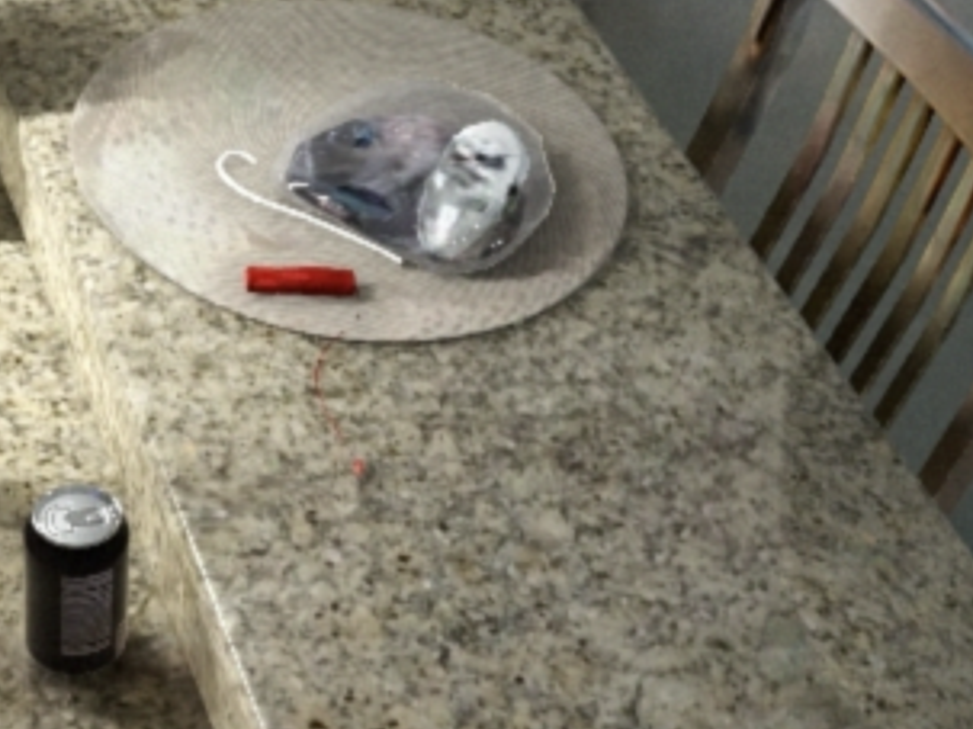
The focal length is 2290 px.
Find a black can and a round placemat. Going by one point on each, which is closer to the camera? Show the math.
Black can: at (69, 621), depth ≈ 144.0 cm
Round placemat: at (178, 81), depth ≈ 178.1 cm
Comparison: 144.0 < 178.1
Answer: black can
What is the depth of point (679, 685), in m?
1.39
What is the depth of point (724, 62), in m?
2.23
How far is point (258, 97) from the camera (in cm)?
177.9
